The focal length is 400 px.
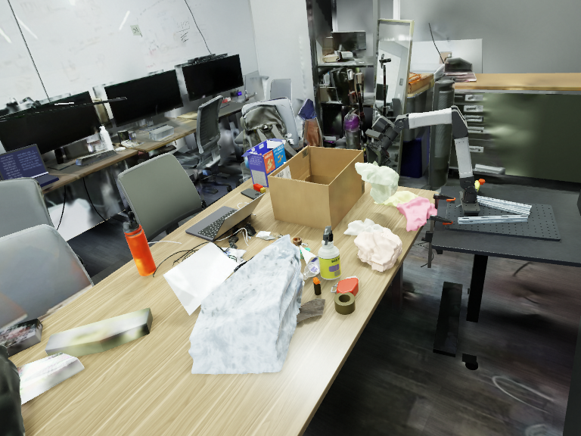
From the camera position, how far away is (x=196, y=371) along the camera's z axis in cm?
135.9

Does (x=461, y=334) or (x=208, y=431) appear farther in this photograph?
(x=461, y=334)

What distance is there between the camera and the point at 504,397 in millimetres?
1872

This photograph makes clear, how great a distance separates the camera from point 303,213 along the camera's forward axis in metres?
2.062

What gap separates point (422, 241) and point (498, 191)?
100.3cm

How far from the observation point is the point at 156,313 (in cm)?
164.8

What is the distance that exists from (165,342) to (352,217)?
1.117 metres

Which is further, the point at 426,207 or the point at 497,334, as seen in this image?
the point at 497,334

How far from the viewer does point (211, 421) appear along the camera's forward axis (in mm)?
1196

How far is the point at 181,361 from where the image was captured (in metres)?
1.412

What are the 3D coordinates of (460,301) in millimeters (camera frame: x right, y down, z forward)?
(981, 483, 2301)

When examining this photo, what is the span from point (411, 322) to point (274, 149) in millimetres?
1346

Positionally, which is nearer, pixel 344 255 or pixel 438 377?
pixel 344 255

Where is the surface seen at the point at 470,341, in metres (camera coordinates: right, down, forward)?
(0.986, 0.672, 2.176)

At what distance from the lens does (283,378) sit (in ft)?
4.257

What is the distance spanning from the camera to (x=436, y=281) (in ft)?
8.609

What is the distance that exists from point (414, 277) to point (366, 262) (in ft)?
3.541
